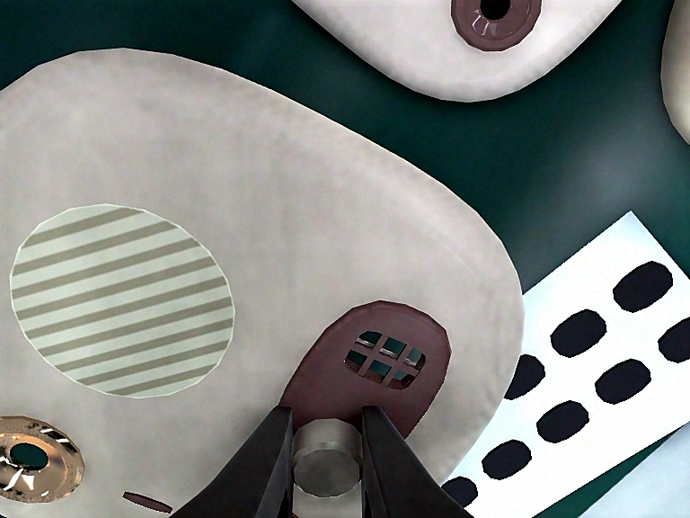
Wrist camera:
The small round fitting seen at x=516, y=26 — how far ahead of the fingertips along the approach axis? [cm] Return JSON.
Answer: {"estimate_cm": 6.4}
Do we move right or left to line up with the small round fitting seen at x=516, y=26? Return JSON.
Answer: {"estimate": "right"}
